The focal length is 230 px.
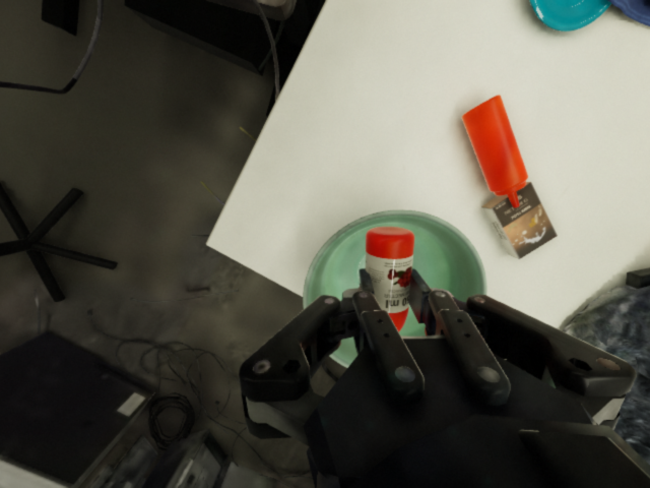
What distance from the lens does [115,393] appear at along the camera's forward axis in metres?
1.261

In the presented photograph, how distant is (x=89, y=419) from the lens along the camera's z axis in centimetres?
114.1

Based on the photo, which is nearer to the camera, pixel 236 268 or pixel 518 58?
pixel 518 58

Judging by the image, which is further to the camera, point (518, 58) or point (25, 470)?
point (25, 470)

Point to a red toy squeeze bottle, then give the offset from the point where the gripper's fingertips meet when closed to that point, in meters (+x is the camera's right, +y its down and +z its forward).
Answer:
(499, 156), offset (0.125, -0.113, 0.045)

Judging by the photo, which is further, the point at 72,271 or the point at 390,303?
the point at 72,271

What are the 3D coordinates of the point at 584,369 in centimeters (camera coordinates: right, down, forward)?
(9.0, 4.3, 7.2)

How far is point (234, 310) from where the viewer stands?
3.985 feet

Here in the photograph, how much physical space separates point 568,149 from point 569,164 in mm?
16

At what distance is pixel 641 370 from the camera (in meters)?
0.243

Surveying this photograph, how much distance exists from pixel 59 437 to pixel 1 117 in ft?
4.238

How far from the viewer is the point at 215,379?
1.336 meters

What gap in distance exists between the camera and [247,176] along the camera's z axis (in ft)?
0.903

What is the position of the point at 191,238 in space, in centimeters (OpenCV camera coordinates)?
(-59.2, -2.4, 113.1)

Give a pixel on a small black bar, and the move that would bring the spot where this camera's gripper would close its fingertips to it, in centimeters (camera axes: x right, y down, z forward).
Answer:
(637,277), offset (34.5, 1.4, 8.6)

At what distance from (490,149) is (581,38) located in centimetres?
14.9

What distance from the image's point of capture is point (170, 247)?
1151mm

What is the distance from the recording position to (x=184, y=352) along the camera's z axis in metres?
1.301

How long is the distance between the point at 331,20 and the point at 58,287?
63.94 inches
